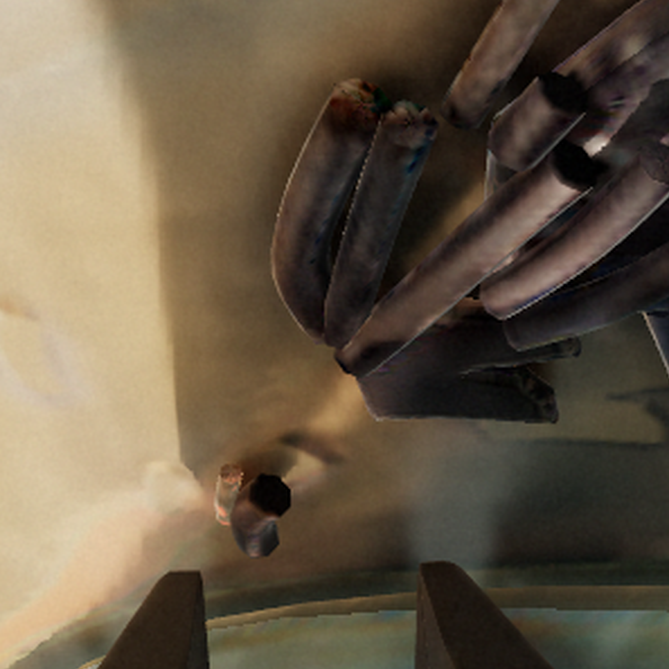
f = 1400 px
Q: Tell me how far into the scene the spot at (611, 152) sits, measured from the camera. Use a full sentence.
A: The depth of the spot at (611, 152) is 0.073 meters.
Q: For the log: distance between the spot at (52, 485) and the small dark cylinder @ (260, 501)? Use a full sentence.
A: The real-world distance between the spot at (52, 485) and the small dark cylinder @ (260, 501) is approximately 0.017 meters.
Q: Compute the depth of the spot at (41, 167) in camera coordinates. Use a full sentence.
A: The camera sees the spot at (41, 167) at a depth of 0.077 meters.
Q: Camera-to-spot at (118, 456) range? Use a full sentence.
A: From the viewpoint of this photo, the spot at (118, 456) is 0.109 meters away.
Q: Now find how far the spot at (41, 167) is from the spot at (611, 152). Use a full sentence.
A: The 3D distance between the spot at (611, 152) and the spot at (41, 167) comes to 0.031 meters.
